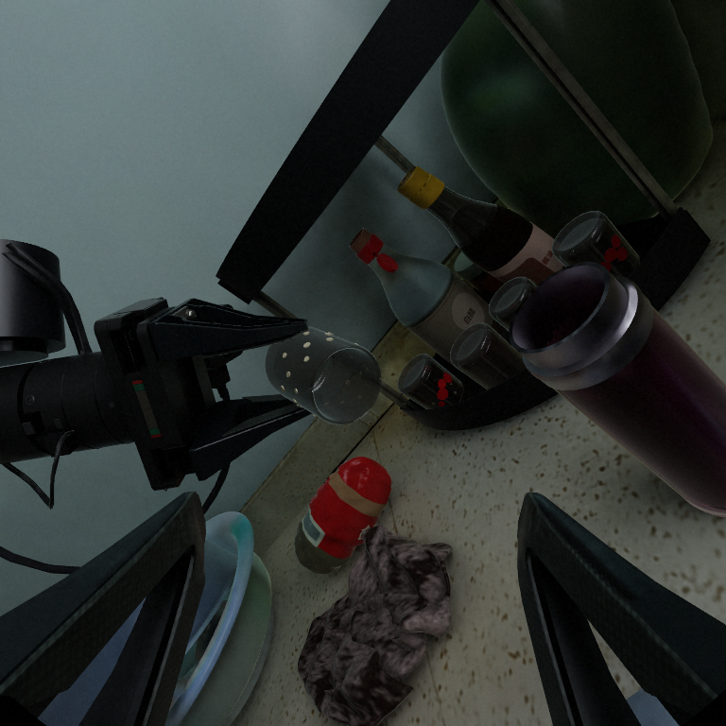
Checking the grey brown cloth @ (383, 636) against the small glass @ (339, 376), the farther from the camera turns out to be the grey brown cloth.
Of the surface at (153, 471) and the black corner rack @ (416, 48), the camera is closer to the surface at (153, 471).
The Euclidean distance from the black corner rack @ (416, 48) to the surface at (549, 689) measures 13.7 inches.
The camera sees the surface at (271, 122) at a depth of 21.4 inches.
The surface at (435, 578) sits 15.2 inches from the camera.
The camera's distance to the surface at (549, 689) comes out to 3.4 inches.
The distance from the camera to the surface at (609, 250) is 15.5 inches.
